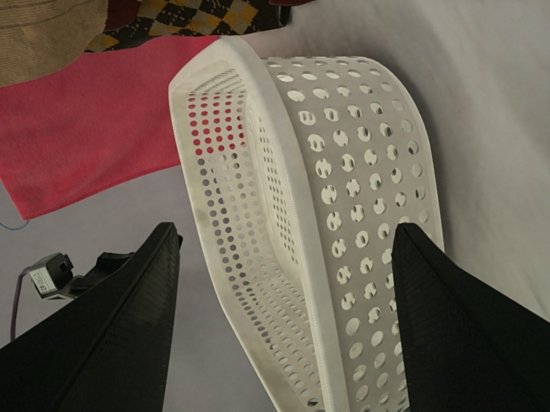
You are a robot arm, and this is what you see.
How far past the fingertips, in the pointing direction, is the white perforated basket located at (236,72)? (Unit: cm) about 18.6 centimetres
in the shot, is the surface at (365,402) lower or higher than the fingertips lower
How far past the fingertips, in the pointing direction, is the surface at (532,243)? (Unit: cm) about 4.7 centimetres
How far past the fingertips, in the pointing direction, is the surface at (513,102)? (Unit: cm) about 5.8 centimetres
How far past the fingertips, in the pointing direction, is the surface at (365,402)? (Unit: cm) about 4.8 centimetres
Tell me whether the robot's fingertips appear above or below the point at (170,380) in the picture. above
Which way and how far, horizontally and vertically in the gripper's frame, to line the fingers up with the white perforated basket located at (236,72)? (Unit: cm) 2.9 centimetres left; 4.1 centimetres up
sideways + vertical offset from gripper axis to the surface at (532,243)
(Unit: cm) 9.9 centimetres right; 1.4 centimetres down
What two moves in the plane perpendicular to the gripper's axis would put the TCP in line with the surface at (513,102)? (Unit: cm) 8.6 centimetres right; 4.0 centimetres up
